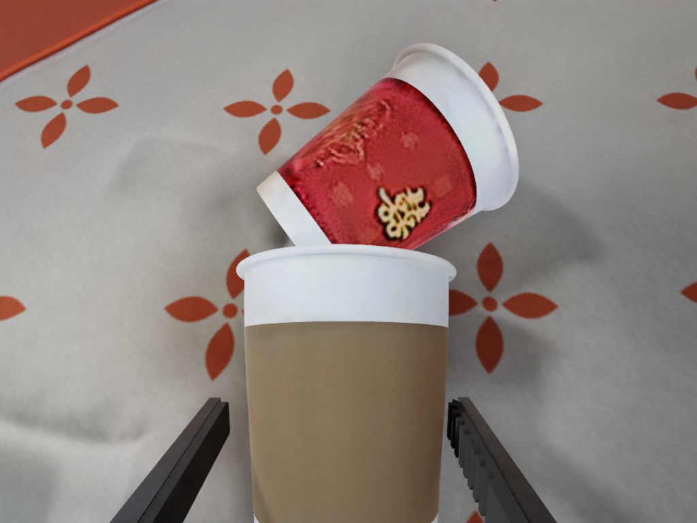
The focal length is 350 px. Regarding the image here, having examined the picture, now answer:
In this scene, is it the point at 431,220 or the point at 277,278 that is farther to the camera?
the point at 431,220

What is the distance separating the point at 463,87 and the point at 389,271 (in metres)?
0.066

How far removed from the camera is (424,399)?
0.096m

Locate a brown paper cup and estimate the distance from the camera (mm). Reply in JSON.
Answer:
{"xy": [332, 383], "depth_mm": 88}

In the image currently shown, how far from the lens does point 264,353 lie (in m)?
0.096

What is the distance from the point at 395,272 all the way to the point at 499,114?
0.205 ft

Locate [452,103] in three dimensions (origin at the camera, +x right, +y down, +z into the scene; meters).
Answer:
(0.034, -0.051, 0.112)

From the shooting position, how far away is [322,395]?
0.088m

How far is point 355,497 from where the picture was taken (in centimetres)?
8.4

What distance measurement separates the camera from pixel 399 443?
0.293 ft

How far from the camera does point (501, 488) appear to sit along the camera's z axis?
0.078 meters

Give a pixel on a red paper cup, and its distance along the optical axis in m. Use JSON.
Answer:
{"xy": [454, 127], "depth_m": 0.113}

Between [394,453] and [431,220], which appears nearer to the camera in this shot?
[394,453]

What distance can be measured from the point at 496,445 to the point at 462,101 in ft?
0.334

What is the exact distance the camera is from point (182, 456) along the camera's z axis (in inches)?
3.49

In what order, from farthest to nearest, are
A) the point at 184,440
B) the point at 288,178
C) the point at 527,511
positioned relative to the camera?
the point at 288,178 > the point at 184,440 > the point at 527,511

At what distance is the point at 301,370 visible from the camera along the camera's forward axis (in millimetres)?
90

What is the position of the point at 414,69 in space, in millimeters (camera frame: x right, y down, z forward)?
(23, -66, 120)

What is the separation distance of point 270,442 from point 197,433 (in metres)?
0.022
